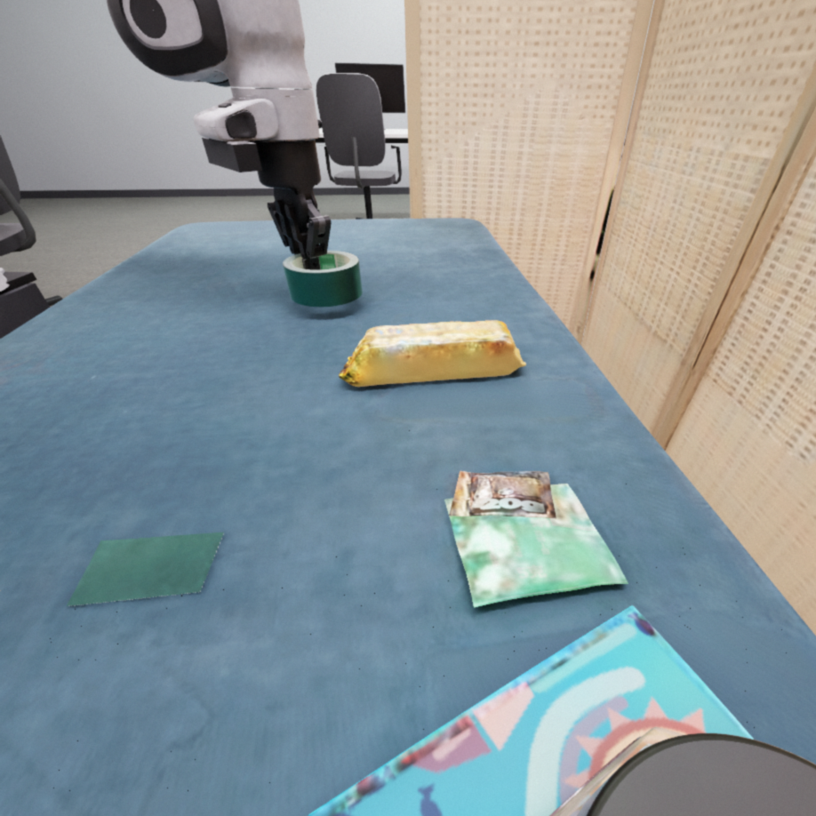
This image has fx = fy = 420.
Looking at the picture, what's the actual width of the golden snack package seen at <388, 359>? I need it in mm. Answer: 61 mm
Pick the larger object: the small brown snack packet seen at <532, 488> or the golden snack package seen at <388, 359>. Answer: the golden snack package
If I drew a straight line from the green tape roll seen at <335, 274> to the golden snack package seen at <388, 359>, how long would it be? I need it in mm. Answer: 196 mm
